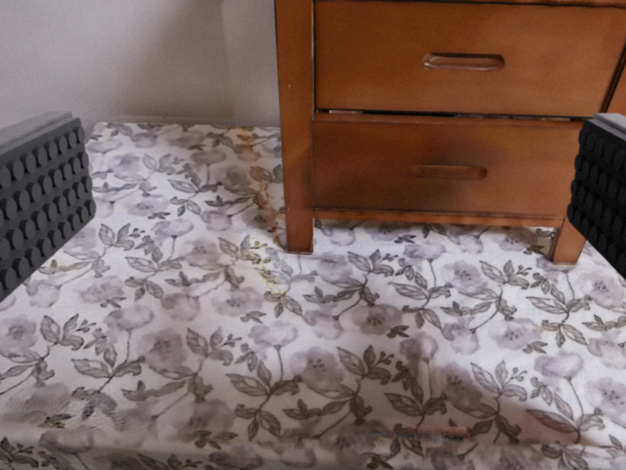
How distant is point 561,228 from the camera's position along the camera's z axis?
0.95 metres

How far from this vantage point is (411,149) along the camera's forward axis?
2.796 feet

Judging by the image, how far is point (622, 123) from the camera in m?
0.10

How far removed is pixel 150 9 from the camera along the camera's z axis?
114.8cm

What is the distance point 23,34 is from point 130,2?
0.24 m

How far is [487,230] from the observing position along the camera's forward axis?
1.05m

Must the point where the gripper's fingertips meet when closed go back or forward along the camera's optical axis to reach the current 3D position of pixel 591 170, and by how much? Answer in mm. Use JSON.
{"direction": "back", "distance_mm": 28}

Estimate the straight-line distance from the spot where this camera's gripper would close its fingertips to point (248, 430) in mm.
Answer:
717

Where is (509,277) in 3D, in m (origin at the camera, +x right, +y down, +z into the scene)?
(0.320, 0.069, 0.974)

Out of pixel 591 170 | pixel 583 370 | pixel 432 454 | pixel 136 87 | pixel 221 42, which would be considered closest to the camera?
pixel 591 170

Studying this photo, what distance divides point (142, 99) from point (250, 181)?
0.34m

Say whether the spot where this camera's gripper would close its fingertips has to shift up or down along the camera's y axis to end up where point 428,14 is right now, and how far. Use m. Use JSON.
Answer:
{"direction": "up", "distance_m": 0.249}

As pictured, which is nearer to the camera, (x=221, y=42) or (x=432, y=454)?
(x=432, y=454)

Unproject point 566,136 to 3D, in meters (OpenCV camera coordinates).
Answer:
(0.347, -0.135, 0.821)

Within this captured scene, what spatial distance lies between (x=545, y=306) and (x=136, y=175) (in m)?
0.77

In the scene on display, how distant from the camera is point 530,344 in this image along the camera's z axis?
88.2 centimetres

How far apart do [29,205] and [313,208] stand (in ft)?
2.79

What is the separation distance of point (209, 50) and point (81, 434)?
0.75m

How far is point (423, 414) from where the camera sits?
0.80m

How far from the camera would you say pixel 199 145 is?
48.40 inches

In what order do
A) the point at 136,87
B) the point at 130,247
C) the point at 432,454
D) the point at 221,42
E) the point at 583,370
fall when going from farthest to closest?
1. the point at 136,87
2. the point at 221,42
3. the point at 130,247
4. the point at 583,370
5. the point at 432,454

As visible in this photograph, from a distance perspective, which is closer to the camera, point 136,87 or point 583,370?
point 583,370

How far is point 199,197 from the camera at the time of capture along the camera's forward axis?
1.11 metres

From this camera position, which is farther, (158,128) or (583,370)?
(158,128)

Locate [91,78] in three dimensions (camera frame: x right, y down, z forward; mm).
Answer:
(-461, -326, 1263)

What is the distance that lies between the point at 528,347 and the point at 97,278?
676mm

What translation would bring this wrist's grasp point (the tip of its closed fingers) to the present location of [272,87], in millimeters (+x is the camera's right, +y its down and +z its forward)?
(-87, -287, 1118)
